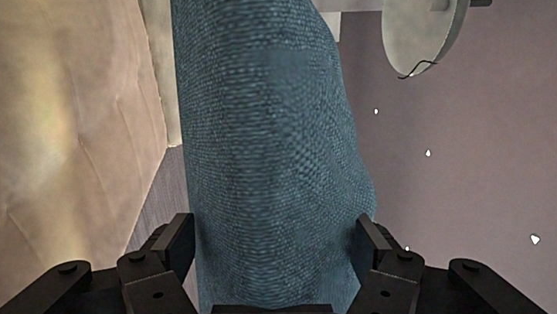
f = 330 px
Input: Is the camera more than 51 cm away from the off-white disc near (416, 40)?
Output: yep
Input: Nearer to camera: the spot at pixel (91, 244), or the spot at pixel (232, 76)? Reply in plain English.
Output: Between the spot at pixel (91, 244) and the spot at pixel (232, 76), the one closer to the camera is the spot at pixel (232, 76).
Input: Estimate how far from the lens the spot at pixel (507, 285) is. Reply in plain English.
Output: The spot at pixel (507, 285) sits 9.1 cm from the camera.
Input: dist the off-white disc near (416, 40) to the spot at pixel (410, 34)? Reply in plain English.
Output: The segment joining the off-white disc near (416, 40) and the spot at pixel (410, 34) has a length of 3.8 cm.
Input: Let me know the depth of the spot at pixel (215, 69). Reply in plain English.
Output: The z-distance from the camera to the spot at pixel (215, 69) is 9.8 cm.
Input: From the camera, how far is the spot at pixel (410, 34)? Reply in plain English.
Output: The distance from the camera to the spot at pixel (410, 34) comes out to 108.0 cm.
Input: What is the distance between the spot at pixel (91, 244) and the spot at pixel (232, 76), measured point to point? Reply in plain English.
Output: A straight line from the spot at pixel (91, 244) to the spot at pixel (232, 76) would be 50.5 cm long.
